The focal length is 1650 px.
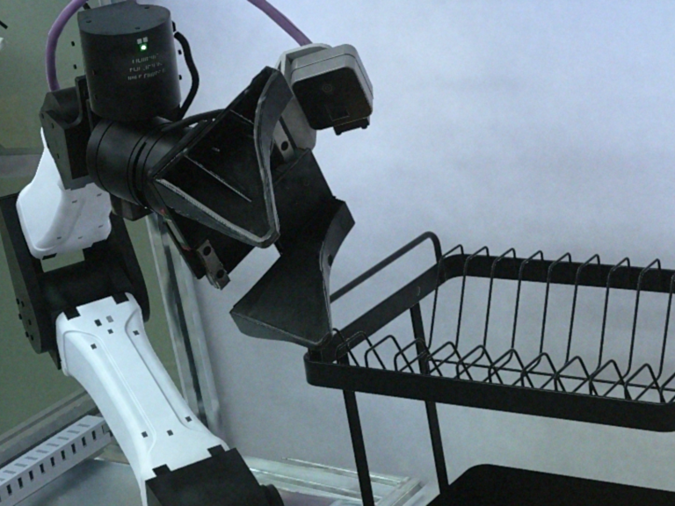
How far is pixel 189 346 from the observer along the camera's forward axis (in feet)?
5.046

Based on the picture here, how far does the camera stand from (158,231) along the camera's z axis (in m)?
1.496

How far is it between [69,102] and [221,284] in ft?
0.583

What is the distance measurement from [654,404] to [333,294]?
0.832 ft

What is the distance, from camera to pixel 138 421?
46.15 inches

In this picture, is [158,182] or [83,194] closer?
[158,182]

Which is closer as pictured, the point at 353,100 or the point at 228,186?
the point at 228,186

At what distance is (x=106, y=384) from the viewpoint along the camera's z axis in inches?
47.47

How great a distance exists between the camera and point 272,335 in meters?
0.958

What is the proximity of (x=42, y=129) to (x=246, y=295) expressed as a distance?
0.213 m

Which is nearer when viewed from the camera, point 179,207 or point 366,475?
point 179,207

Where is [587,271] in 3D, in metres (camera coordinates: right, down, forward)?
(0.177, 0.013, 1.169)

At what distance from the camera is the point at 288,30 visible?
104.9 centimetres

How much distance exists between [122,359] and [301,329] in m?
0.316

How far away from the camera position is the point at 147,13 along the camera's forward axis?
1000 millimetres

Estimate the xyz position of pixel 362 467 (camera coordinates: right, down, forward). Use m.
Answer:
(0.017, 0.149, 1.150)

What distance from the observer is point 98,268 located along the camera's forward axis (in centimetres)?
129.6
